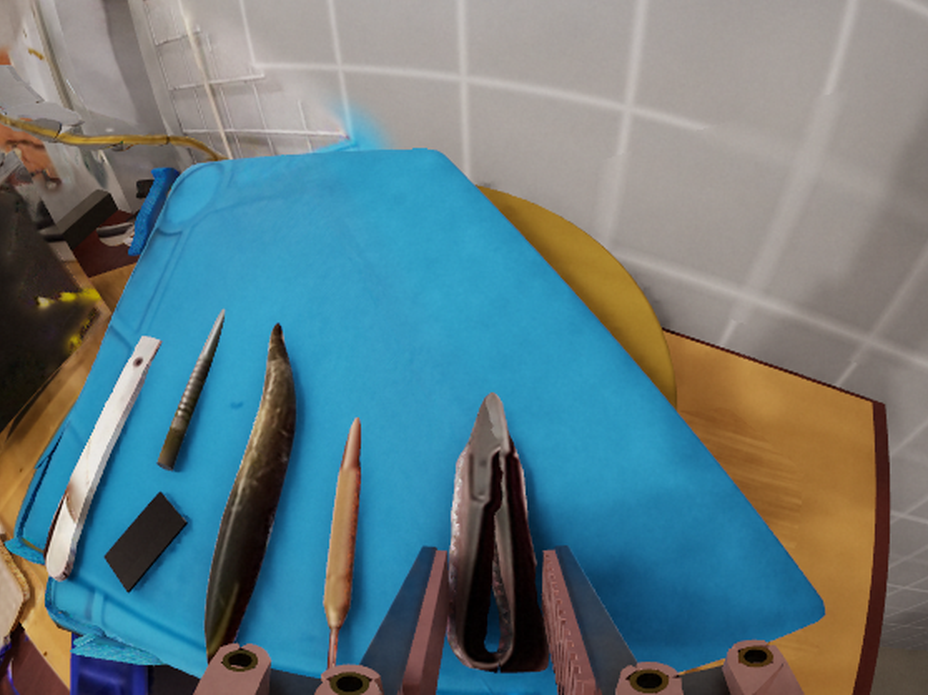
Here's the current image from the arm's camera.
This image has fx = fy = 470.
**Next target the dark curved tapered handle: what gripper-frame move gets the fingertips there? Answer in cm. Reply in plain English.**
Approximately 8.2 centimetres to the left, 0.8 centimetres up and 1.5 centimetres forward.

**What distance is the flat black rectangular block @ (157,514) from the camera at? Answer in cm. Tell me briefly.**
About 13.1 centimetres.

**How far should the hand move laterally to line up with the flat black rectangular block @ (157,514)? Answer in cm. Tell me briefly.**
12.7 centimetres to the left.

